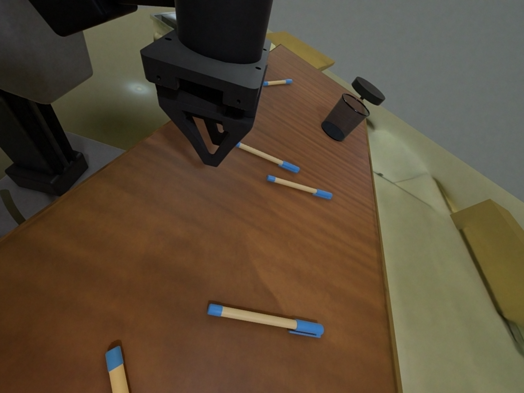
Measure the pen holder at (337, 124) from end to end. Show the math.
Actual span ≈ 12.6 cm
Edge pixels: (326, 134), (359, 100)
Span in the image = sqrt((359 - 326)^2 + (134 - 100)^2) = 47 px
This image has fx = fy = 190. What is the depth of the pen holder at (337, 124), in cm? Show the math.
Distance from the camera = focal length * actual span / span in the image = 190 * 12.6 / 47 = 50.9 cm
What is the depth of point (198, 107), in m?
0.129
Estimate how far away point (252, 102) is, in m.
0.112
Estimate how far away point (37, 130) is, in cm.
50.9
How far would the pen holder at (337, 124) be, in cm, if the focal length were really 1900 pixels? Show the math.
Distance from the camera = focal length * actual span / span in the image = 1900 * 12.6 / 47 = 509.4 cm
